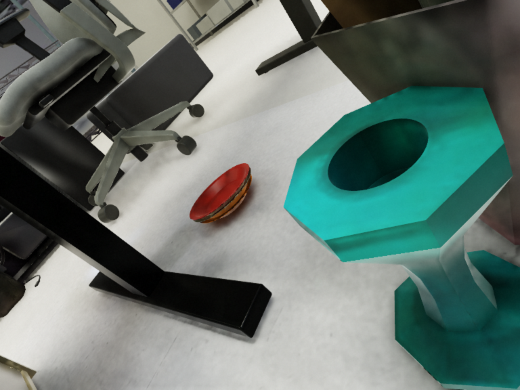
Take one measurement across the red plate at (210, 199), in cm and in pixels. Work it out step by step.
Physical size ≈ 17.3 cm
Edges: (192, 219), (248, 164)
Size in pixels = √((248 − 192)² + (219 − 164)²) = 78 px
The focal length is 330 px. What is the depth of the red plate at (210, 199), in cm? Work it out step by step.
Depth = focal length × physical size / size in pixels = 330 × 17.3 / 78 = 73.2 cm
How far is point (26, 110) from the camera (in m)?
1.062
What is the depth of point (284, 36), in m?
1.664
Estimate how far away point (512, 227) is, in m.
0.301
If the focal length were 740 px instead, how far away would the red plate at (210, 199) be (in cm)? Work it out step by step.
Depth = focal length × physical size / size in pixels = 740 × 17.3 / 78 = 164.1 cm
